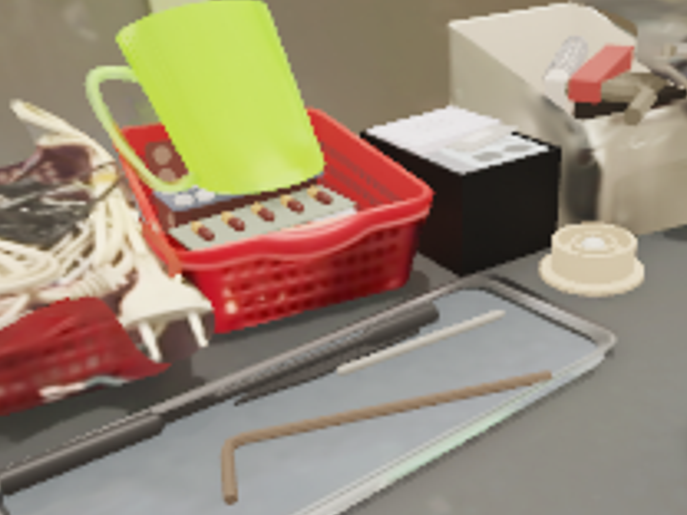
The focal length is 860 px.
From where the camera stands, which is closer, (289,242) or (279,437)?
(279,437)

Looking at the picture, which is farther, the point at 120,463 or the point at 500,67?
the point at 500,67

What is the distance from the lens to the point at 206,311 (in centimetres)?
34.1

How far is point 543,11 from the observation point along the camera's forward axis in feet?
1.746

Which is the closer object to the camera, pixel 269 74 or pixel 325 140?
pixel 269 74

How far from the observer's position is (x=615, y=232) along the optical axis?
44.1 cm

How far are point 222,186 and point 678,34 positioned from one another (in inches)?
9.97

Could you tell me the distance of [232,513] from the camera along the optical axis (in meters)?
0.288

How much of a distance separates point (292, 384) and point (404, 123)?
0.644ft

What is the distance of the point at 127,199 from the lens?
16.29 inches

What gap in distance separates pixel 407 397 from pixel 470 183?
128 mm

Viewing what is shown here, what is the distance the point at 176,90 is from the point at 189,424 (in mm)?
186

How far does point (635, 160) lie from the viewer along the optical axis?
0.455 metres

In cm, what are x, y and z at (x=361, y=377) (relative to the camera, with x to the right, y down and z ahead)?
(0.7, 5.1, 36.0)

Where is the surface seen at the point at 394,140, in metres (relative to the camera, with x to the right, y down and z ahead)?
(0.028, -0.061, 0.473)

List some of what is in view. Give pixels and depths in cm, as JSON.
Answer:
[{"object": "green mug", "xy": [239, 130], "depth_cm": 45.9}]

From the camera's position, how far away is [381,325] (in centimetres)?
37.9

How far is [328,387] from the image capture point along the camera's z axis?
355 millimetres
